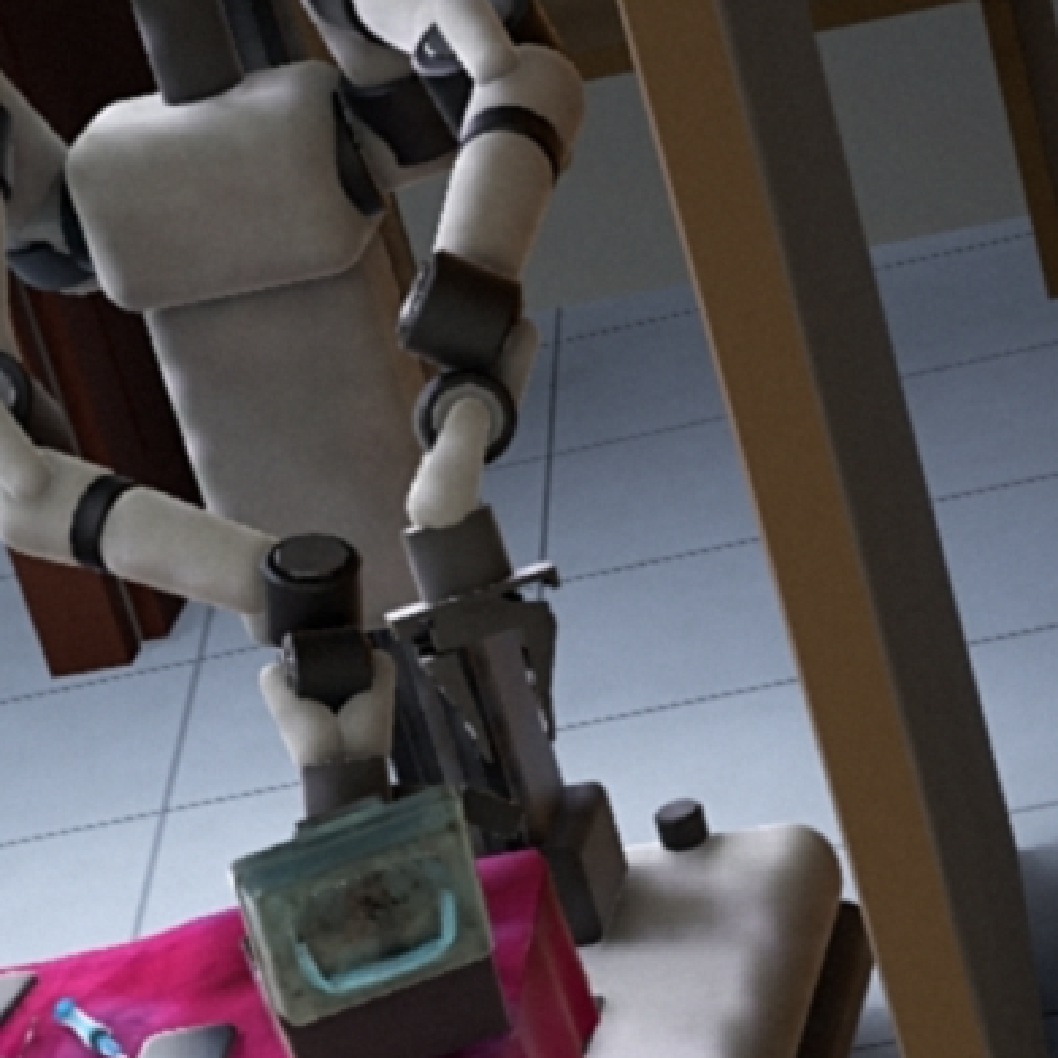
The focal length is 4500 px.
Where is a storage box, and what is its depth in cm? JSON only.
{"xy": [374, 956], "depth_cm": 278.0}
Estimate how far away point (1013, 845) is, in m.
3.826
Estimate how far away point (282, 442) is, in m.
3.233
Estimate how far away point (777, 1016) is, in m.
3.384
